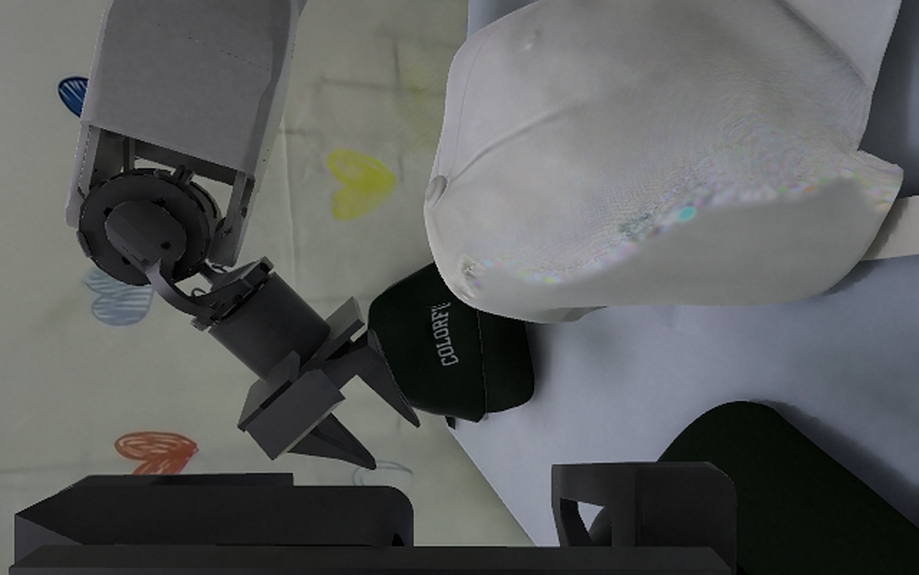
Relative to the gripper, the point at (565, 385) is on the right.
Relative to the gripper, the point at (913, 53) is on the right.
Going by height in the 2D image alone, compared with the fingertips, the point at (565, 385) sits higher.
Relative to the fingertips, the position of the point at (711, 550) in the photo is lower.
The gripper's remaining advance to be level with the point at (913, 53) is 1 in.
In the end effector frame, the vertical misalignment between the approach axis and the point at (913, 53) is 6 in up.
